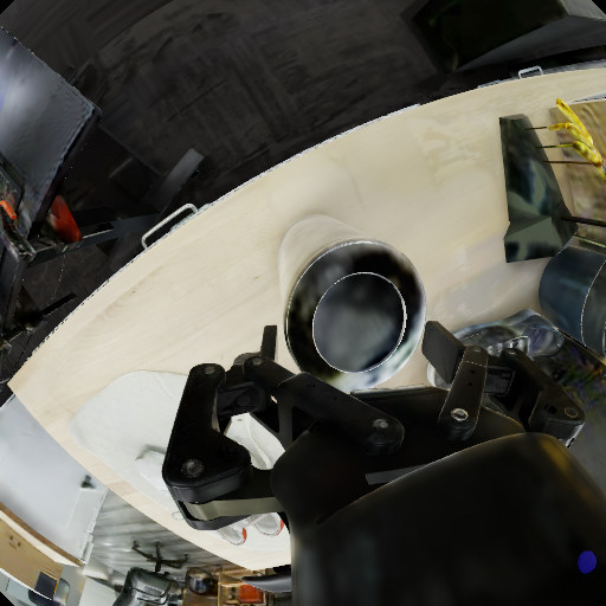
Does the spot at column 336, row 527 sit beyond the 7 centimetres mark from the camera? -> no
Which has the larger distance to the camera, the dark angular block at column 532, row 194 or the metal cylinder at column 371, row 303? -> dark angular block
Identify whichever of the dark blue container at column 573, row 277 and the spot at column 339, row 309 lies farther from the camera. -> dark blue container at column 573, row 277
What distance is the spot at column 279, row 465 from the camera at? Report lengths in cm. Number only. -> 6.7
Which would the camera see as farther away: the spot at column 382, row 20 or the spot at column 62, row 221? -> spot at column 382, row 20
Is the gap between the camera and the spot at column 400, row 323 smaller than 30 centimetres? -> yes
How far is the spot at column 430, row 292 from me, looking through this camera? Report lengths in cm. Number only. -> 32.9
